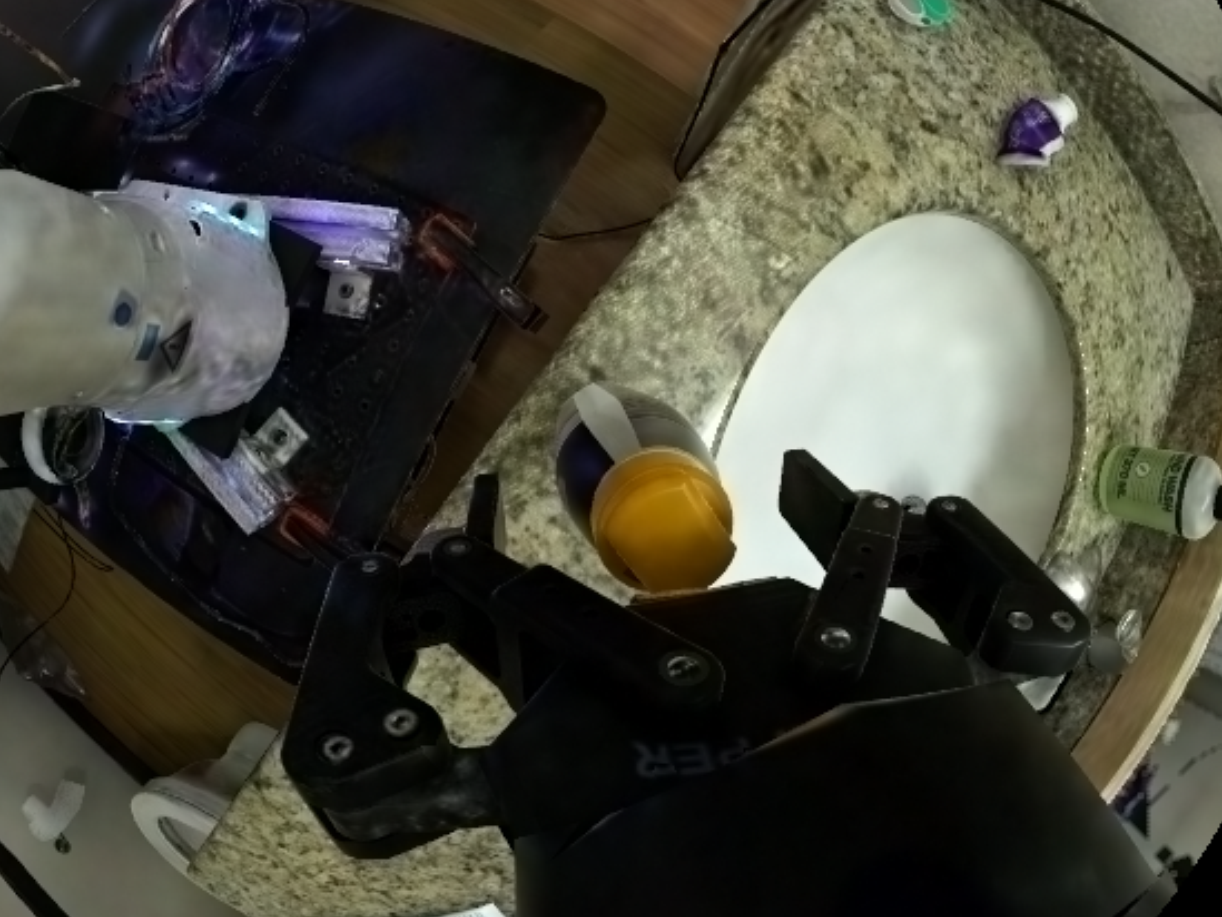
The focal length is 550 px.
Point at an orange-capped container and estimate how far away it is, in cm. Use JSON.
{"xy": [608, 419], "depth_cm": 16.4}
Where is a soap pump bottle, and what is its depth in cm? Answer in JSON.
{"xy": [1129, 488], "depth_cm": 26.4}
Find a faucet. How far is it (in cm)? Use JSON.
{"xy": [1105, 642], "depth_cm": 23.9}
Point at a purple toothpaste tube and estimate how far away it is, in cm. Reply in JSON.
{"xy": [1029, 139], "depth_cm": 27.1}
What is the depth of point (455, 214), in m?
0.400
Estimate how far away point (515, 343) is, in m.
1.144
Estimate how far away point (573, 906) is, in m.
0.036
